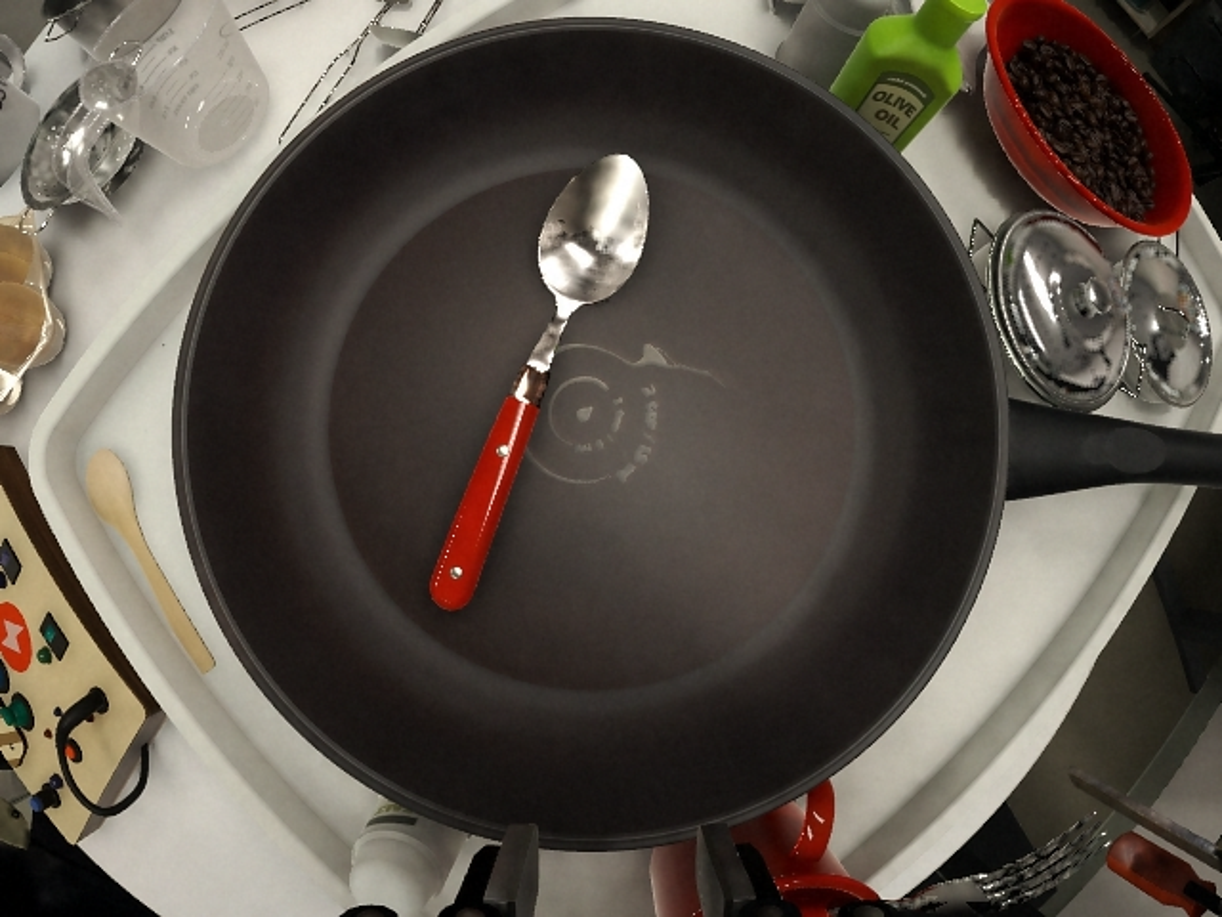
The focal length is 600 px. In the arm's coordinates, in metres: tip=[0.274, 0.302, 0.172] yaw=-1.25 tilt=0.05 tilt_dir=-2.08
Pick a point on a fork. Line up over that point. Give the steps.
Fork: at (938, 898)
Spot straight below the gripper: (607, 717)
Gap right in the picture ≈ 0.105 m
Gap up in the picture ≈ -0.044 m
Picture right, in the arm's axes = (cos(yaw), sin(yaw)) = (cos(-1.25), sin(-1.25)) = (0.315, -0.949)
Picture up, in the arm's axes = (-sin(yaw), cos(yaw)) = (0.949, 0.315)
Move = gap right × picture right + gap up × picture up = 0.105 × (0.315, -0.949) + (-0.044) × (0.949, 0.315) = (-0.009, -0.114) m
Target = tip + move = (0.274, 0.302) + (-0.009, -0.114) = (0.265, 0.188) m
Distance to move = √((-0.009)² + (-0.114)²) = 0.114 m
Lined up before moving (within 0.02 m)? 0.114 ≥ 0.02, so no
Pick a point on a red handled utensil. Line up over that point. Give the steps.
Red handled utensil: at (592, 237)
Spot straight below the gripper: (607, 717)
Gap right in the picture ≈ -0.005 m
Gap up in the picture ≈ 0.197 m
Picture right, in the arm's axes = (cos(yaw), sin(yaw)) = (cos(-1.25), sin(-1.25)) = (0.315, -0.949)
Picture up, in the arm's axes = (-sin(yaw), cos(yaw)) = (0.949, 0.315)
Move = gap right × picture right + gap up × picture up = -0.005 × (0.315, -0.949) + 0.197 × (0.949, 0.315) = (0.185, 0.067) m
Target = tip + move = (0.274, 0.302) + (0.185, 0.067) = (0.459, 0.369) m
Distance to move = √(0.185² + 0.067²) = 0.197 m
Lined up before moving (within 0.02 m)? 0.197 ≥ 0.02, so no
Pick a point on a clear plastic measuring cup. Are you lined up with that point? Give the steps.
Clear plastic measuring cup: at (188, 106)
Spot straight below the gripper: (607, 717)
Gap right in the picture ≈ -0.190 m
Gap up in the picture ≈ 0.262 m
Picture right, in the arm's axes = (cos(yaw), sin(yaw)) = (cos(-1.25), sin(-1.25)) = (0.315, -0.949)
Picture up, in the arm's axes = (-sin(yaw), cos(yaw)) = (0.949, 0.315)
Move = gap right × picture right + gap up × picture up = -0.190 × (0.315, -0.949) + 0.262 × (0.949, 0.315) = (0.189, 0.263) m
Target = tip + move = (0.274, 0.302) + (0.189, 0.263) = (0.463, 0.565) m
Distance to move = √(0.189² + 0.263²) = 0.324 m
Lined up (within 0.02 m)? 0.324 ≥ 0.02, so no
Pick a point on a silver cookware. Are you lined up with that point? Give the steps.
Silver cookware: at (1079, 295)
Spot straight below the gripper: (607, 717)
Gap right in the picture ≈ 0.207 m
Gap up in the picture ≈ 0.175 m
Picture right, in the arm's axes = (cos(yaw), sin(yaw)) = (cos(-1.25), sin(-1.25)) = (0.315, -0.949)
Picture up, in the arm's axes = (-sin(yaw), cos(yaw)) = (0.949, 0.315)
Move = gap right × picture right + gap up × picture up = 0.207 × (0.315, -0.949) + 0.175 × (0.949, 0.315) = (0.231, -0.141) m
Target = tip + move = (0.274, 0.302) + (0.231, -0.141) = (0.505, 0.161) m
Distance to move = √(0.231² + (-0.141)²) = 0.271 m
Lined up (within 0.02 m)? 0.271 ≥ 0.02, so no
